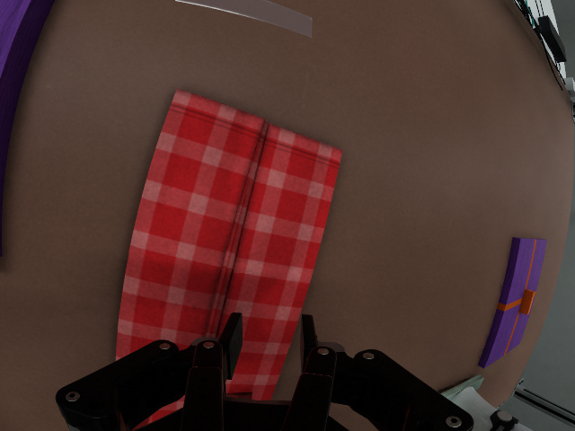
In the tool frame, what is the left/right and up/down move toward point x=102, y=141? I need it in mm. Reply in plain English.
Getting the TCP in line with point x=102, y=141 takes 139 millimetres to the left and 120 millimetres up.
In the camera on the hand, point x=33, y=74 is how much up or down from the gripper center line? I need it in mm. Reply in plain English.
In tool coordinates, the vertical delta from the gripper's pointing axis to point x=33, y=74 is 183 millimetres up.
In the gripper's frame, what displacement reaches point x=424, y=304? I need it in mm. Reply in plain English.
The TCP reaches point x=424, y=304 after a tool-frame translation of 200 millimetres to the right, 80 millimetres down and 203 millimetres forward.
